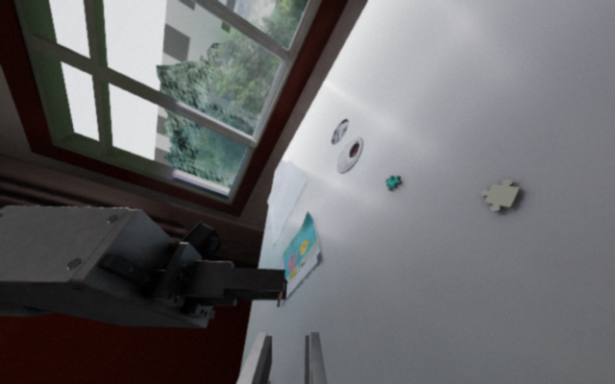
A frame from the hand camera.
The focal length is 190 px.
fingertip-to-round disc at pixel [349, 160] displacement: right 3.1 in; up 5.3 in; forward 8.4 in
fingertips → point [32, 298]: 6.0 in
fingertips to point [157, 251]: left 3.7 in; up 1.5 in; forward 1.4 in
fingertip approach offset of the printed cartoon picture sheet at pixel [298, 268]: 9.4 in
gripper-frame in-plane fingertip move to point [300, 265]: left 0.1 in; down 1.8 in
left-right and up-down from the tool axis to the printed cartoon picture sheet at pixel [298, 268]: left 0.3 in; down 2.1 in
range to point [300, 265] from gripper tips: 9.5 in
